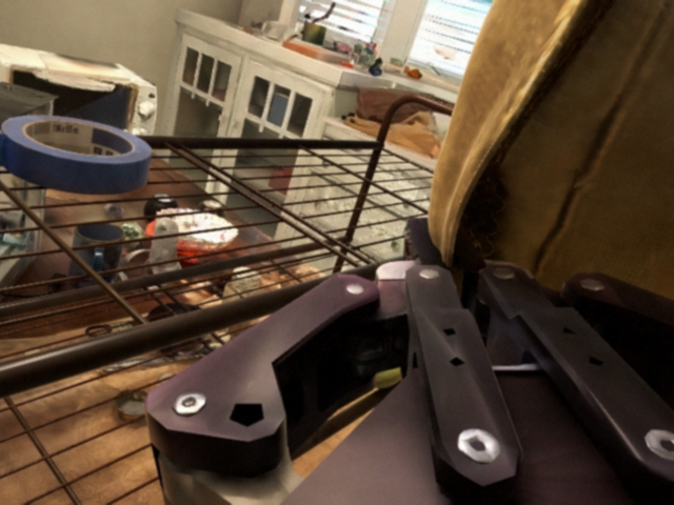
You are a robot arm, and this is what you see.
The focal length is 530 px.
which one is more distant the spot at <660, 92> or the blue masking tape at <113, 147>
blue masking tape at <113, 147>

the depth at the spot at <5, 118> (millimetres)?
610

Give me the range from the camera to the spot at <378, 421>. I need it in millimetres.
87

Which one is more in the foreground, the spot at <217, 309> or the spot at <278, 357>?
spot at <278, 357>

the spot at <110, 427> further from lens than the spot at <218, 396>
yep

